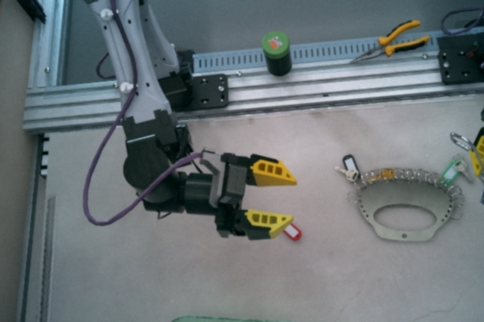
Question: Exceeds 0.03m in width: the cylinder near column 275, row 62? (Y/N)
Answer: Y.

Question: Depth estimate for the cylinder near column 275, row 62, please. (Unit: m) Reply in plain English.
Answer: The camera is 1.231m from the cylinder near column 275, row 62.

